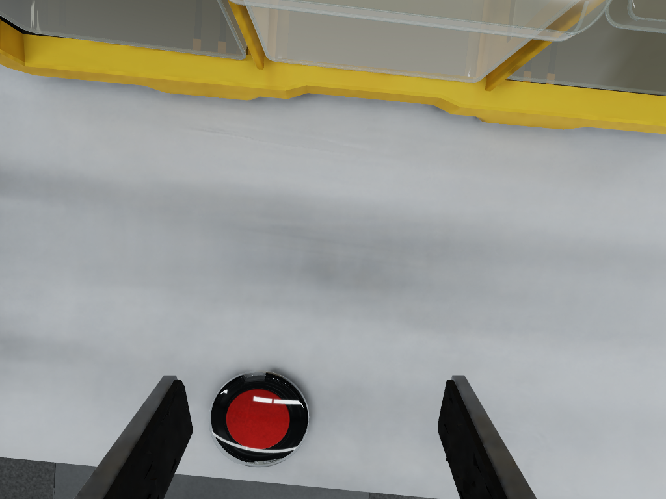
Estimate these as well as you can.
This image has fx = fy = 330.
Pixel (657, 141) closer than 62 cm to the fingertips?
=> yes
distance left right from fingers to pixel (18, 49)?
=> 15.0 cm left
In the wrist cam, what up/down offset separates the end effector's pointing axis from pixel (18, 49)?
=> 12.0 cm up
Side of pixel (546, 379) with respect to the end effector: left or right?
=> right
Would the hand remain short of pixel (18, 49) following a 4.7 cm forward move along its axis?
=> yes
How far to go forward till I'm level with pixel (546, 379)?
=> about 8.2 cm
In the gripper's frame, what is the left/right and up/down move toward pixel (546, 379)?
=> 14.5 cm right and 6.9 cm down
